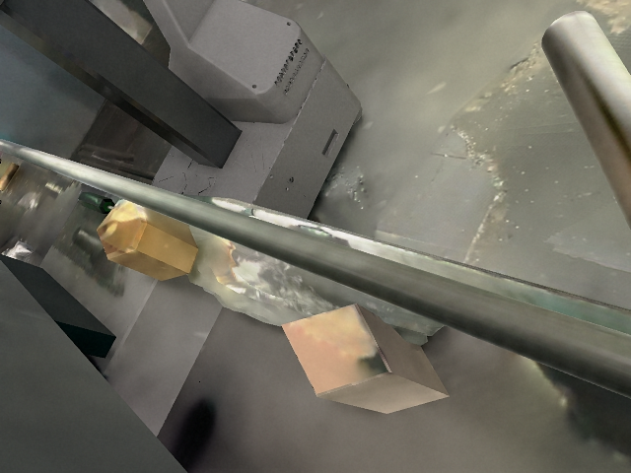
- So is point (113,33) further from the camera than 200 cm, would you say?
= Nope
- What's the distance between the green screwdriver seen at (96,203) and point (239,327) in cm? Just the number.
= 30.1
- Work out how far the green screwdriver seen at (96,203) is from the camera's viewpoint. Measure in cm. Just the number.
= 66.3
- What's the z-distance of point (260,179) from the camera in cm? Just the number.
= 105.1
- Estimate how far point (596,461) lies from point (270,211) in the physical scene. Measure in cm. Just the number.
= 43.9
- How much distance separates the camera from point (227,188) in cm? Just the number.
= 111.1
